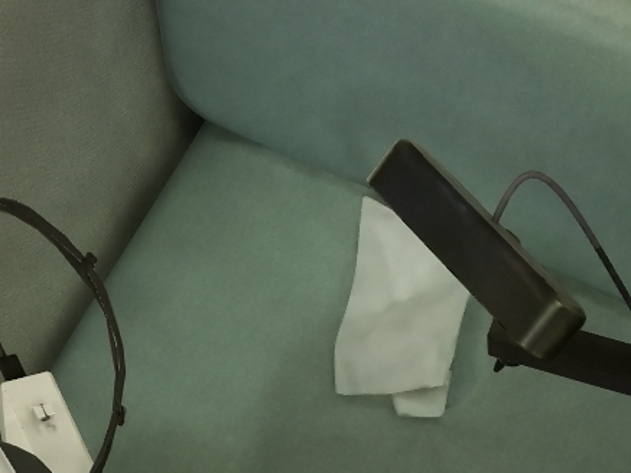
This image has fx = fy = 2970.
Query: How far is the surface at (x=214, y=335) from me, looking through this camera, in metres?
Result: Looking through the camera, the surface at (x=214, y=335) is about 2.53 m away.
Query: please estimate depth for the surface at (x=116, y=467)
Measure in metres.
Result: The depth of the surface at (x=116, y=467) is 2.49 m.
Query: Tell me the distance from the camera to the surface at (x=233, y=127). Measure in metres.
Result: From where the picture was taken, the surface at (x=233, y=127) is about 2.56 m away.
